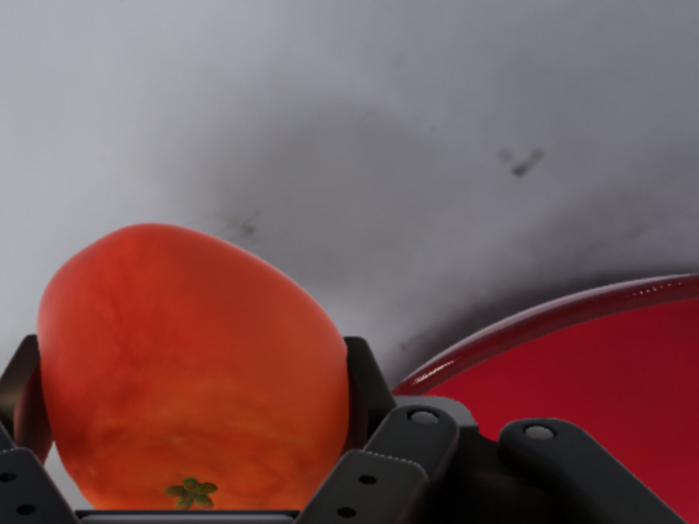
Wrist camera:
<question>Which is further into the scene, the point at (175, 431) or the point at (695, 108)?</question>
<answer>The point at (695, 108)</answer>
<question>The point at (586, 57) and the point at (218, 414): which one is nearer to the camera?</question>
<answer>The point at (218, 414)</answer>
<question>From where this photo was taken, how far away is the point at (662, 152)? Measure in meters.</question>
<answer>0.272 meters</answer>
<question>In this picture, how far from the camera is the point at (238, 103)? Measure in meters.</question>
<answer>0.248 meters</answer>
